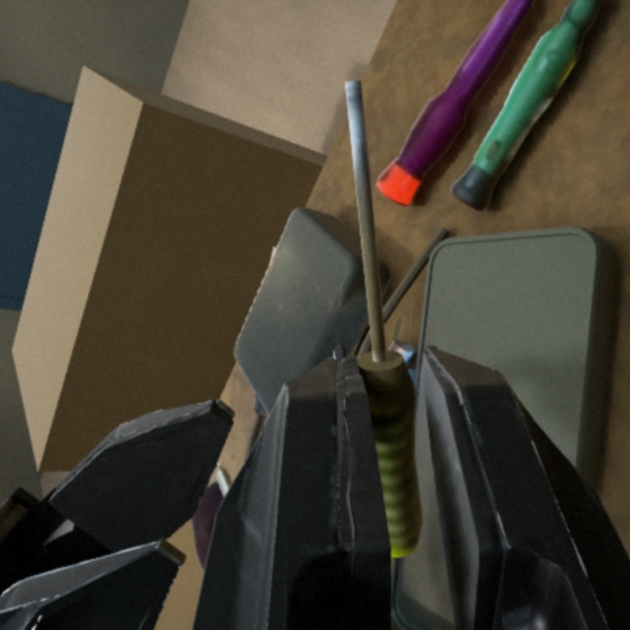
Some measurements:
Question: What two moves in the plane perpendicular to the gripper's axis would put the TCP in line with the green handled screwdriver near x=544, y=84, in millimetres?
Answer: right by 71 mm, then up by 27 mm

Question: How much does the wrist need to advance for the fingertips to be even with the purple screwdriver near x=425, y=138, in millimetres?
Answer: 181 mm

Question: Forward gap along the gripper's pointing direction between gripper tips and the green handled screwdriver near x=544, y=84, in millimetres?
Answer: 149 mm

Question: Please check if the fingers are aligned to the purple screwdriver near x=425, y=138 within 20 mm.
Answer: no

